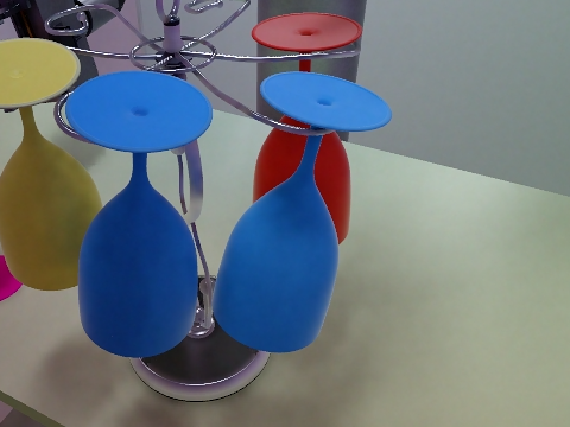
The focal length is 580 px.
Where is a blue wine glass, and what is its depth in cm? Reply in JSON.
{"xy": [137, 230], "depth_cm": 33.3}
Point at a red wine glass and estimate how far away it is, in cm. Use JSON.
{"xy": [293, 27], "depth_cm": 40.8}
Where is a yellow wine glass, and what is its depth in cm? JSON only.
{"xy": [38, 192], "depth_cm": 38.8}
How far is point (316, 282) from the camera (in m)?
0.364
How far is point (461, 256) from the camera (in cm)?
66.0
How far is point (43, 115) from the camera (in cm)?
93.4
